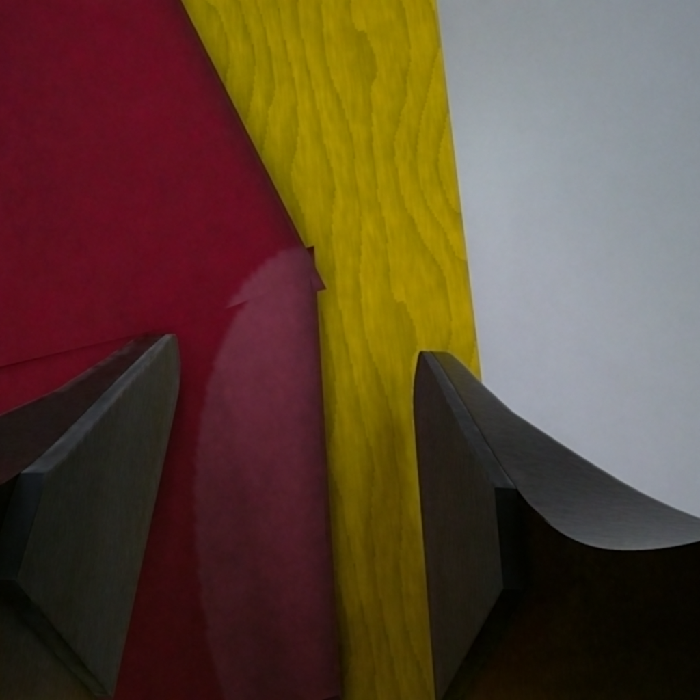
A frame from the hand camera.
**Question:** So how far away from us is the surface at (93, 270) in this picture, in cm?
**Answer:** Estimated at 17.1 cm.

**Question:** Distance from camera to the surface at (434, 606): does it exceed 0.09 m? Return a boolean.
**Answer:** true

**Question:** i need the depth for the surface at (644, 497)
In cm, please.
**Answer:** Its depth is about 8.2 cm.

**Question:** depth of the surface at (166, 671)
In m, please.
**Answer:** About 0.171 m.

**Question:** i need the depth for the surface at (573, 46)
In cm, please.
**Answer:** Around 28.2 cm.

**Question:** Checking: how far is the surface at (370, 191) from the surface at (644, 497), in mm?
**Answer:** Around 121 mm, point to point.

